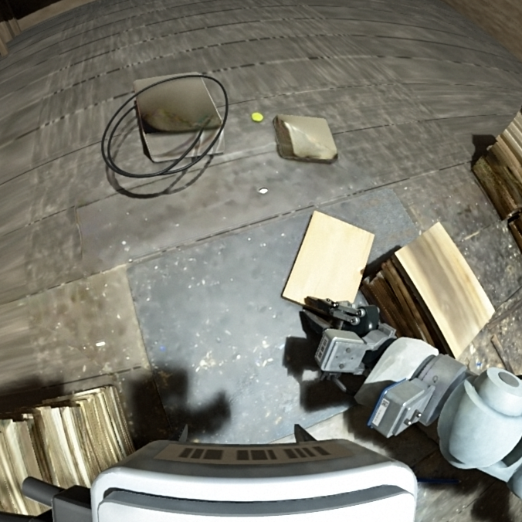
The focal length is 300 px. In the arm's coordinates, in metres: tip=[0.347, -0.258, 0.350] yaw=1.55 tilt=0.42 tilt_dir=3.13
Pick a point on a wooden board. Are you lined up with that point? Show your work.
Wooden board: at (449, 276)
Spot straight below the gripper: (239, 396)
Error right in the picture ≈ 0.294 m
Error up in the picture ≈ 0.140 m
Picture right, in the arm's axes = (cos(yaw), sin(yaw)) = (cos(1.55), sin(1.55)) = (0.021, 1.000)
Picture up, in the arm's axes = (-sin(yaw), cos(yaw)) = (-1.000, 0.021)
Move = error right * picture right + error up * picture up = 0.294 * (0.021, 1.000) + 0.140 * (-1.000, 0.021) = (-0.134, 0.297) m
Target = tip + move = (0.347, -0.258) + (-0.134, 0.297) = (0.213, 0.039) m
Distance to move = sqrt((-0.134)^2 + 0.297^2) = 0.326 m
Lined up (within 0.02 m)? 0.326 >= 0.02, so no
